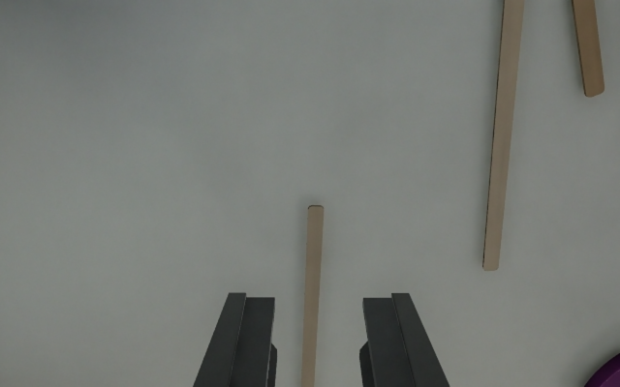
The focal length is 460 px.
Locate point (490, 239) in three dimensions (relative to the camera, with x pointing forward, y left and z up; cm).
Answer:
(15.8, -6.2, -1.6)

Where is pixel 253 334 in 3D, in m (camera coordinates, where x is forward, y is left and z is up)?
(0.108, 0.013, -0.033)

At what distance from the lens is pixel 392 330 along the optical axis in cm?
10.9

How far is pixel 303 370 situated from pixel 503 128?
0.12 metres

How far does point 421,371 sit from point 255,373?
0.04m

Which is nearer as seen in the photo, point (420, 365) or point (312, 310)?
point (420, 365)

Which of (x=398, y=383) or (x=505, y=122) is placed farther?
(x=505, y=122)

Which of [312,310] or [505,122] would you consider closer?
[505,122]

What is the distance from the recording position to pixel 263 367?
0.326 ft

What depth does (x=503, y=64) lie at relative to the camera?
13.2cm

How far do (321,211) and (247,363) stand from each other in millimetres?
63

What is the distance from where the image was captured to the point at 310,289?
0.17m

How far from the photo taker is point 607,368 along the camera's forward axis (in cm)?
18.4

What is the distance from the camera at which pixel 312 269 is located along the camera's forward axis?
0.16 metres

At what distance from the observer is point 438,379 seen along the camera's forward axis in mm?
95

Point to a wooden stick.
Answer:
(514,30)

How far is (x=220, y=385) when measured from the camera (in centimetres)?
9.4
